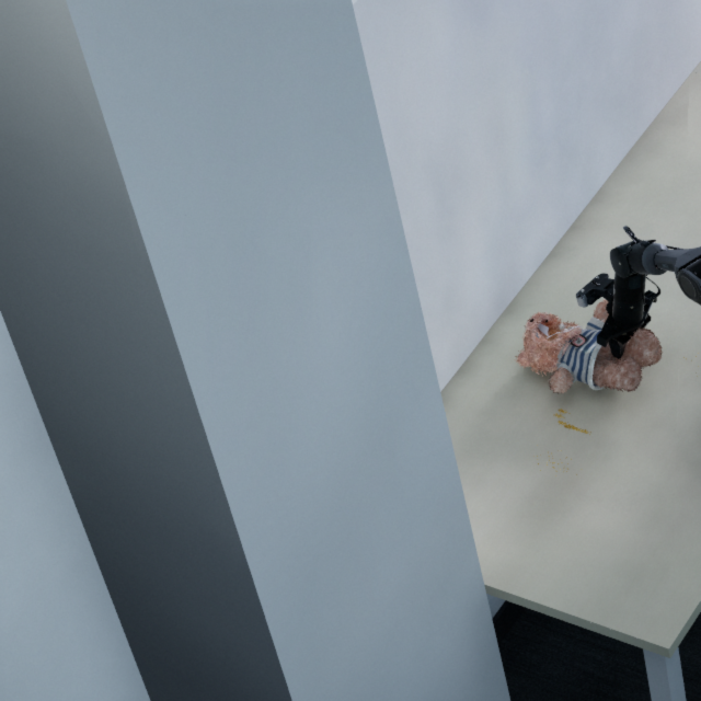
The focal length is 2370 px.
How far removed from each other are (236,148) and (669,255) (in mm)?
1176

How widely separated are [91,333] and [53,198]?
251mm

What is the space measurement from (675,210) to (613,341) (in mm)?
527

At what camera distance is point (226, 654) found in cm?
375.1

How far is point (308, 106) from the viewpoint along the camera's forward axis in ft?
10.982

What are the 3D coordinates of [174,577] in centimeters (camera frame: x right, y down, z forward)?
(-27.3, 35.3, 367.7)

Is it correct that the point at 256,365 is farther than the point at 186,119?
Yes

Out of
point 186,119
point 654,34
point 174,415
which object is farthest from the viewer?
point 654,34

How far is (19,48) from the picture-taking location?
2974mm

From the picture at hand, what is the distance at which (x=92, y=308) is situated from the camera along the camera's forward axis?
3.286m

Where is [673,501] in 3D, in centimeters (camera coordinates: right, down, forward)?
(58.0, 27.1, 425.6)

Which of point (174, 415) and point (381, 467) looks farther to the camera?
point (381, 467)

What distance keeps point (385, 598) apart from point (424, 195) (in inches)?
32.44

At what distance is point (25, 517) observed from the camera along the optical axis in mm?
3604

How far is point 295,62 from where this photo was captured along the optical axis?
10.803ft

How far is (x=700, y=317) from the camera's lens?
460.0 centimetres

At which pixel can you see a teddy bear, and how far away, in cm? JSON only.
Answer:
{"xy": [575, 359], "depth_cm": 446.3}

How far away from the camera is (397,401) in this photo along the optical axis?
12.366 feet
